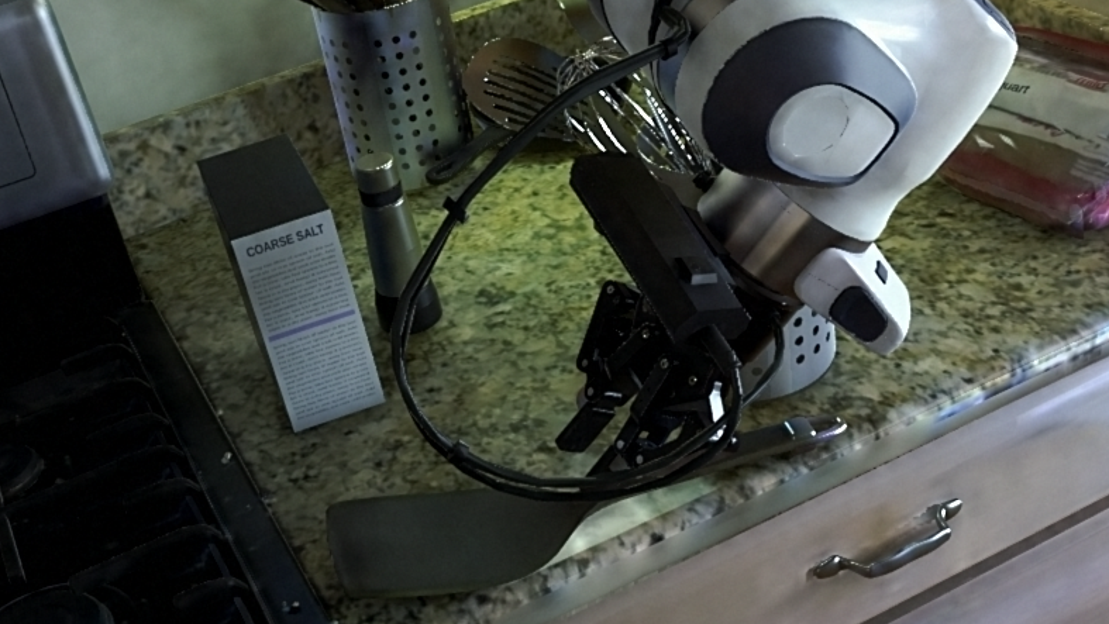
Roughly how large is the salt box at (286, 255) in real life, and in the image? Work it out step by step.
True size ≈ 21.0 cm
Edge pixels: (249, 144), (341, 416)
Size in the image = √((341 - 249)² + (416 - 144)²) = 287 px
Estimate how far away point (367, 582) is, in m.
0.858
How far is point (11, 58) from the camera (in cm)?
109.1
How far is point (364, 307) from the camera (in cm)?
116.4
